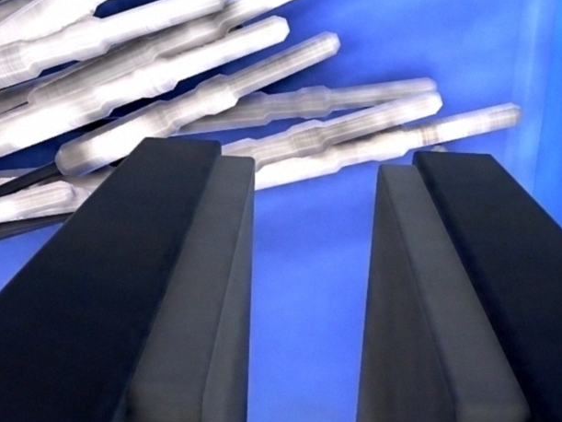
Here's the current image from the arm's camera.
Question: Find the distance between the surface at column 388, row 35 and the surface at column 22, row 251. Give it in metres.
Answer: About 0.067 m.

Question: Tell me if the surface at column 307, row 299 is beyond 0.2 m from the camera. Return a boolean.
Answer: false

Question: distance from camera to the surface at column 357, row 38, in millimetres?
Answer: I'd say 112 mm.

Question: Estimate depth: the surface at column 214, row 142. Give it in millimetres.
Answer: Roughly 65 mm.

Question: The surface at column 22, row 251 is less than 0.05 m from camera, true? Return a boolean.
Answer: false

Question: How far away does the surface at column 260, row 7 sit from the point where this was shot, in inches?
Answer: About 3.6 in from the camera.

